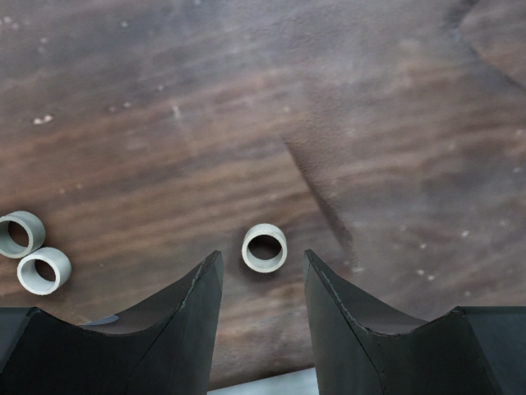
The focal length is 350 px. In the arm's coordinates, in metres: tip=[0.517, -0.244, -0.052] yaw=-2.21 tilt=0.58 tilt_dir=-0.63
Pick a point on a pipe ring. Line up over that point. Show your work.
Pipe ring: pixel (263, 228)
Going straight down, the gripper lands at: (263, 232)
Gap right in the image ≈ 0.000 m
Gap up in the image ≈ 0.001 m
Image right, in the arm's axes = (cos(yaw), sin(yaw)) = (cos(-2.21), sin(-2.21)) = (-0.597, -0.803)
Image up, in the arm's axes = (-sin(yaw), cos(yaw)) = (0.803, -0.597)
Move = gap right × image right + gap up × image up = 0.000 × (-0.597, -0.803) + 0.001 × (0.803, -0.597) = (0.001, -0.001) m
Goal = tip + move = (0.517, -0.244) + (0.001, -0.001) = (0.518, -0.245) m
Length of the move = √(0.001² + (-0.001)²) = 0.001 m
Already lined up (within 0.02 m)? 0.001 < 0.02, so yes
